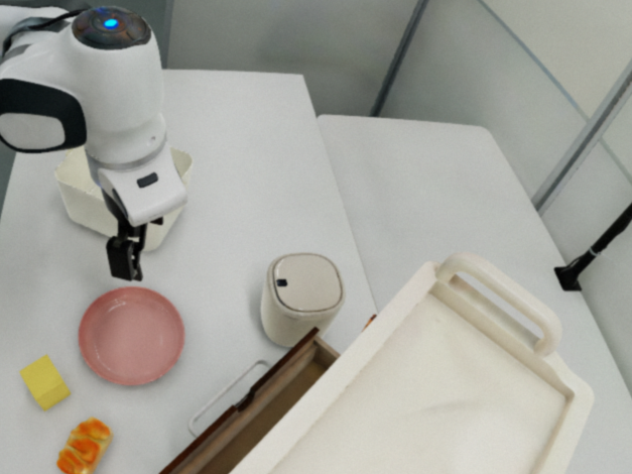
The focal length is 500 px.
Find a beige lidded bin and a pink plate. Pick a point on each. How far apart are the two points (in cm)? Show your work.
Beige lidded bin: pixel (304, 281), depth: about 86.4 cm
Pink plate: pixel (143, 332), depth: about 85.1 cm
Gap in the image plane: about 31.6 cm
Depth gap = 86.4 - 85.1 = 1.3 cm
Distance = sqrt(gap in the image plane^2 + depth gap^2) = sqrt(31.6^2 + 1.3^2) = 31.6 cm
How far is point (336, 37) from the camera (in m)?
1.953
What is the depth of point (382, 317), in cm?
48.0
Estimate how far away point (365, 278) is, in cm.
108.6
